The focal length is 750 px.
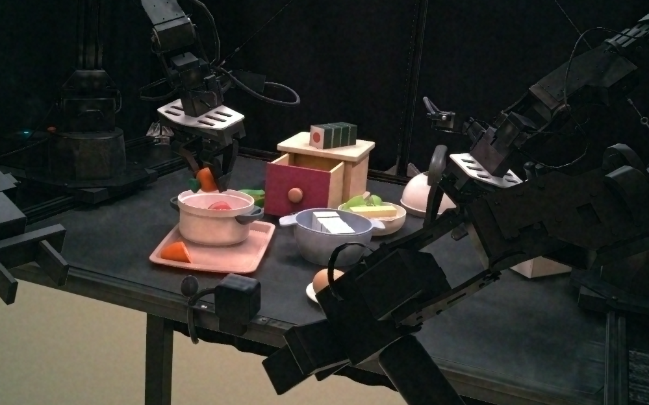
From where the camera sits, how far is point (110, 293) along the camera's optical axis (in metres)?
0.961

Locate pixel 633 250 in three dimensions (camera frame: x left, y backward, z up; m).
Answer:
(-0.170, -0.411, -0.027)

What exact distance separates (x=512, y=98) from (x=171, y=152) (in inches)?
29.42

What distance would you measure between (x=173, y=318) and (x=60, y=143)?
48.2cm

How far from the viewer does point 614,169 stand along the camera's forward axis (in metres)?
0.411

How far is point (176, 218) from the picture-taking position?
1234 mm

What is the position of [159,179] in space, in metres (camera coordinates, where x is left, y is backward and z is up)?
(0.320, -1.455, 0.045)

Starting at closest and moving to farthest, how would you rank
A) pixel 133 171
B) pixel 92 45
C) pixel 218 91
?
1. pixel 218 91
2. pixel 92 45
3. pixel 133 171

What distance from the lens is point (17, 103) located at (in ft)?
4.582

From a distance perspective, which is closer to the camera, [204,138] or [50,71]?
[204,138]

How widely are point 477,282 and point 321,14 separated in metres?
1.240

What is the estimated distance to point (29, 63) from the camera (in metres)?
1.406

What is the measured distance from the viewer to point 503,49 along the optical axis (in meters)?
1.460

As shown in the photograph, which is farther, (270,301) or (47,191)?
(47,191)

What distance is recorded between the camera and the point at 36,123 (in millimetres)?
1444

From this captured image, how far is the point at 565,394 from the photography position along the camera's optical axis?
0.791m

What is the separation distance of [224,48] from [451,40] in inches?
20.05

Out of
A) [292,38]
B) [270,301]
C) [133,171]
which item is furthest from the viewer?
[292,38]

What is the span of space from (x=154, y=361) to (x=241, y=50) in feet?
2.621

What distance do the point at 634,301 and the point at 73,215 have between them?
844 millimetres

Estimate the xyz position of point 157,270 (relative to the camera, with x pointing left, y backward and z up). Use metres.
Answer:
(0.226, -1.014, -0.093)

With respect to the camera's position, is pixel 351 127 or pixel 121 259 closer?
pixel 121 259

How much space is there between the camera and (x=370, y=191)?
4.929ft
